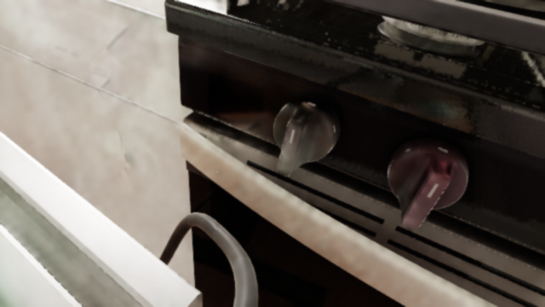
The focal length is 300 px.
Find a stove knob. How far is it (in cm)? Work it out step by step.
Position in the image: (421, 185)
Edge pixels: (396, 196), (460, 150)
Apparent span = √((460 − 396)² + (196 − 150)²) = 79 px
True span ≈ 5.3 cm
Distance from the camera = focal length × true span ÷ apparent span = 300 × 5.3 ÷ 79 = 20.1 cm
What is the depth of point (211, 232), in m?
0.163
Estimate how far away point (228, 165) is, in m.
0.279
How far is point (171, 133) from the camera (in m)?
0.436
